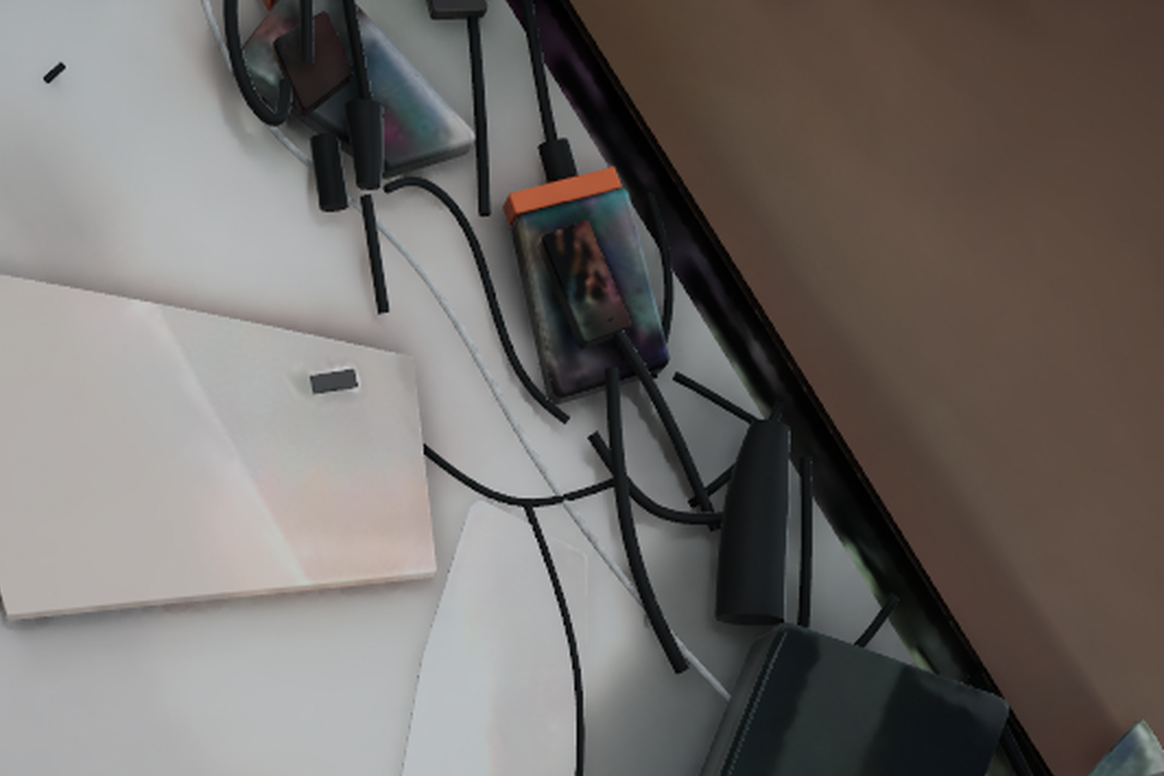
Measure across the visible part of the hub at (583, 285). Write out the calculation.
Physical size: about 5.1 cm
Endpoints: (526, 300), (648, 270)
Apparent size = sqrt((648 - 526)^2 + (300 - 270)^2) = 126 px
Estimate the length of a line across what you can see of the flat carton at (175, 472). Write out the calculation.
Physical size: about 12.0 cm
Endpoints: (158, 304), (188, 600)
Apparent size = sqrt((188 - 158)^2 + (600 - 304)^2) = 298 px
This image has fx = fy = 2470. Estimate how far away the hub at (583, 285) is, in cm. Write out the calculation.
Distance = focal length * physical size / apparent size = 2470 * 5.1 / 126 = 100.0 cm
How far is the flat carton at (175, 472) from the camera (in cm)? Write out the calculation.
Distance = focal length * physical size / apparent size = 2470 * 12.0 / 298 = 99.5 cm
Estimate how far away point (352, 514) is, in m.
0.98
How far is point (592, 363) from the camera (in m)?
0.99
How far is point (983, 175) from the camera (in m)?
1.03
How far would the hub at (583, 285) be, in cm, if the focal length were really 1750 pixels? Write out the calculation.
Distance = focal length * physical size / apparent size = 1750 * 5.1 / 126 = 70.8 cm
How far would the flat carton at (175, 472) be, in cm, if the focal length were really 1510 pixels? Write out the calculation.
Distance = focal length * physical size / apparent size = 1510 * 12.0 / 298 = 60.8 cm
